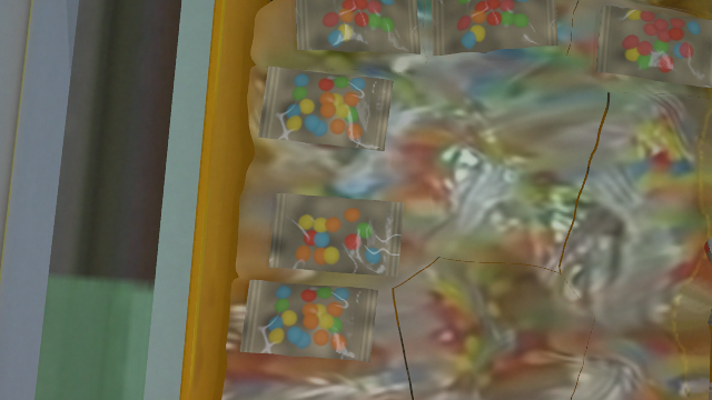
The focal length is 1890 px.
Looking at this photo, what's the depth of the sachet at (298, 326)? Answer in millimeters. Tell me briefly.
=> It's about 459 millimeters away.
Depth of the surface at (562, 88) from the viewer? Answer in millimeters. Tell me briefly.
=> About 483 millimeters.
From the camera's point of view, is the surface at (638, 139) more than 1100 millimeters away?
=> No.
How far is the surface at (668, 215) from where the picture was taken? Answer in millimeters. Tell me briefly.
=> 476 millimeters or so.
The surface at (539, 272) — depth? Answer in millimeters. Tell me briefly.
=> About 473 millimeters.
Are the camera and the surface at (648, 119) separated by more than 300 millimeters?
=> Yes.
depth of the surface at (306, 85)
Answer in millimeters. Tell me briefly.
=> Roughly 475 millimeters.
